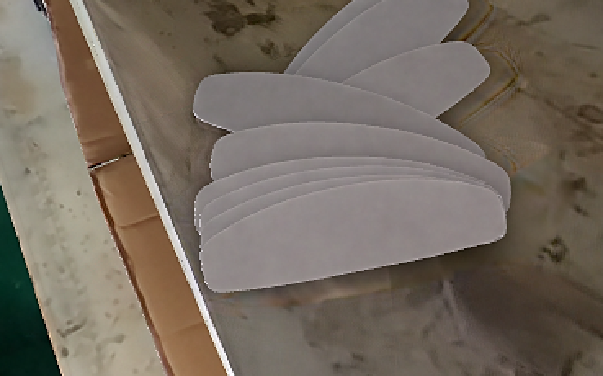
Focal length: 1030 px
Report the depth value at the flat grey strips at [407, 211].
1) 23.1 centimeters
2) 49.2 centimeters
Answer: 2) 49.2 centimeters
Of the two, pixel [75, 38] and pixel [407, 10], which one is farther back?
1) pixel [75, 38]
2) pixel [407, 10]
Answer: 1) pixel [75, 38]
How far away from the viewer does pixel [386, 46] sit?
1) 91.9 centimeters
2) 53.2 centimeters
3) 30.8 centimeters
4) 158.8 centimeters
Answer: 2) 53.2 centimeters
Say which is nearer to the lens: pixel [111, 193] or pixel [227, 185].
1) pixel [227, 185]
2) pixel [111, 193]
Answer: 1) pixel [227, 185]
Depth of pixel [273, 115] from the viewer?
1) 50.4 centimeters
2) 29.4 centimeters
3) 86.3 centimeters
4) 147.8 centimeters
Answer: 1) 50.4 centimeters
